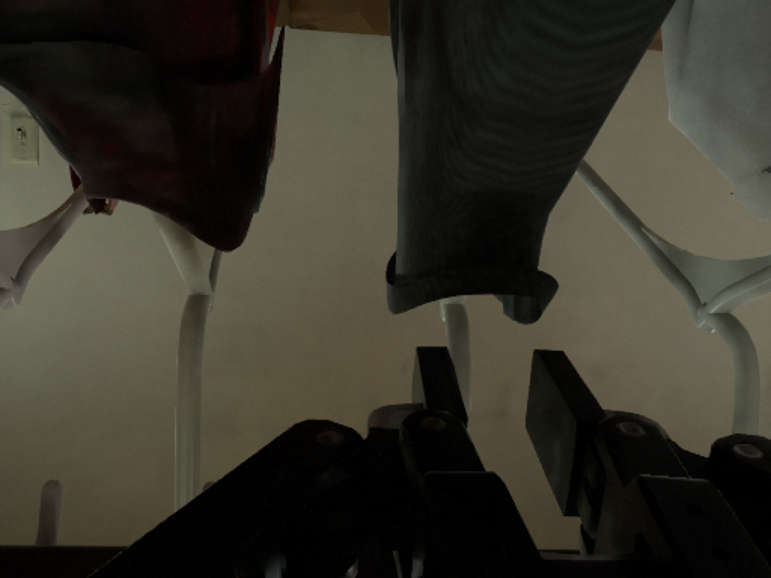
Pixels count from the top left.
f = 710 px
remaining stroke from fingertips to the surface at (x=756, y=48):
17 cm
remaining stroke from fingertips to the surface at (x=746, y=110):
16 cm
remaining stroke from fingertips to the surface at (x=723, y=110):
19 cm
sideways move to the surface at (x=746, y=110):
right: 14 cm
